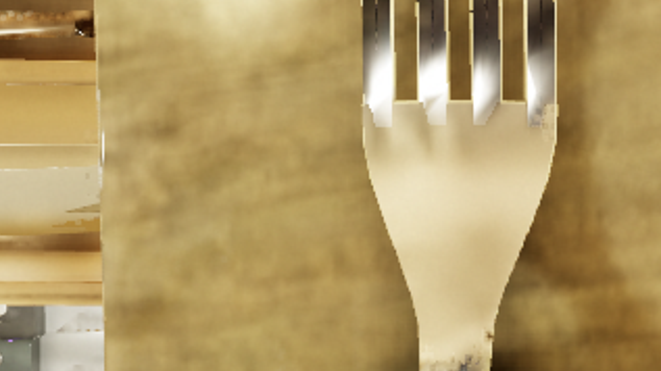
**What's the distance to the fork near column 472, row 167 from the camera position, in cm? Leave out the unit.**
9

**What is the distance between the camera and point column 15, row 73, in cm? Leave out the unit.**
22

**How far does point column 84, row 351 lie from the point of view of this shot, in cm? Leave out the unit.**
27

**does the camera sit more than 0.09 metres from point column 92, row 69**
yes

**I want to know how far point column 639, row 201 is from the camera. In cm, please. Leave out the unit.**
9

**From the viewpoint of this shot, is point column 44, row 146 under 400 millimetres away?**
yes

